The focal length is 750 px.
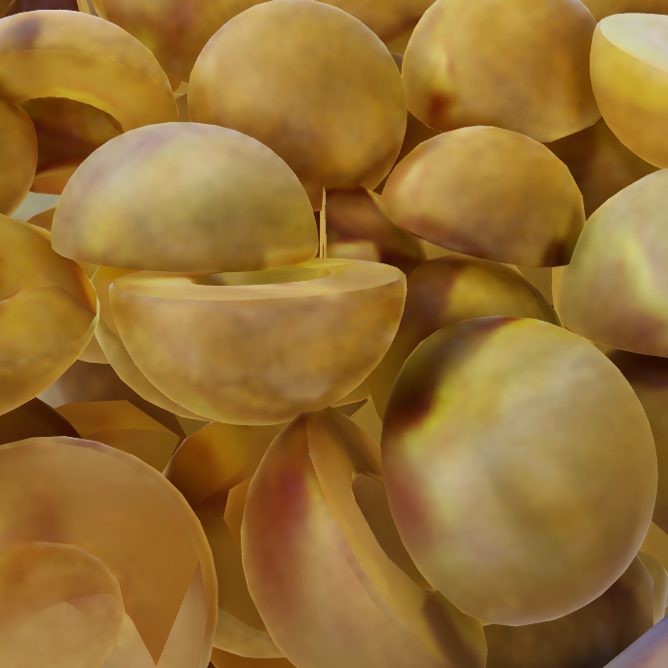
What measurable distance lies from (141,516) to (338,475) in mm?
36

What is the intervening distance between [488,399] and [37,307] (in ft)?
0.303

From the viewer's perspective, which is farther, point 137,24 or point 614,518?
point 137,24

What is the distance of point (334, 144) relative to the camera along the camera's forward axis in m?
0.201

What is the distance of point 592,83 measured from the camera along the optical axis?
0.207 meters

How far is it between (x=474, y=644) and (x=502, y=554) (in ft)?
0.072

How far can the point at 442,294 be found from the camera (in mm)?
186

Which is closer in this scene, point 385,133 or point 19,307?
point 19,307

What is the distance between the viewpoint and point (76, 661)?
149 millimetres

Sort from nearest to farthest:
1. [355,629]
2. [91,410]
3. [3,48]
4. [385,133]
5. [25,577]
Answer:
[355,629] → [25,577] → [3,48] → [385,133] → [91,410]

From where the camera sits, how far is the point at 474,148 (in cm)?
19.1

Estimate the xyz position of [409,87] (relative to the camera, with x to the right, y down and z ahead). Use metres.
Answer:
(0.024, -0.078, 0.232)

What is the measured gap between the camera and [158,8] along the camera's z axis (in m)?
0.225

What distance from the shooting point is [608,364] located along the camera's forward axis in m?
0.158

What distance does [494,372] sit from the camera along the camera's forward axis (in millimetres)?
146

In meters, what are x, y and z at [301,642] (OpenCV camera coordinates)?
(-0.005, 0.052, 0.133)

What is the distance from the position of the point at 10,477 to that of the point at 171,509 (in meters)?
0.030
